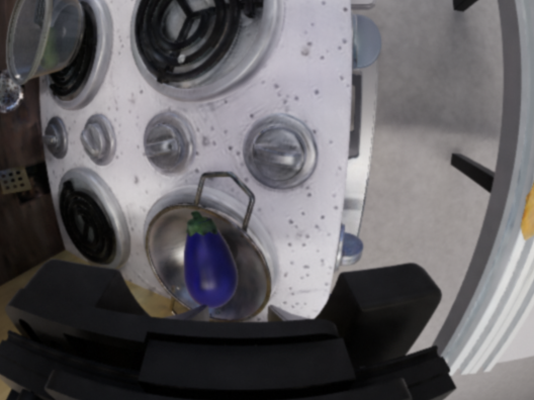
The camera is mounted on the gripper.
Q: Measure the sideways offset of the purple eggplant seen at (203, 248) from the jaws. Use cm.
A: left: 2.1
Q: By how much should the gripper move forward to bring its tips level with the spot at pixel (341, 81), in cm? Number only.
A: 6.5
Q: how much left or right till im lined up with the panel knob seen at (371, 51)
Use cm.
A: right: 11.2
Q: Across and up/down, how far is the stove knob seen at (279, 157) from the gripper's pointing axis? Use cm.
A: right: 2.8, then up: 7.6
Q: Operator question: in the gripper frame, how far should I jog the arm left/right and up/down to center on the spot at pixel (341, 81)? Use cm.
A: right: 6.9, then up: 12.4
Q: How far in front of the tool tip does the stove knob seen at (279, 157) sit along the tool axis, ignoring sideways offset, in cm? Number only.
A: 5.4
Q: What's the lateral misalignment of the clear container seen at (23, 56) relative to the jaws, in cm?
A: left: 23.7
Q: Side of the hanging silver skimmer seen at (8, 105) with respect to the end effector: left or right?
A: left
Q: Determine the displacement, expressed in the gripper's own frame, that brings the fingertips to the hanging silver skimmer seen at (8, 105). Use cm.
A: left: 25.0, then up: 12.1, then forward: 11.5
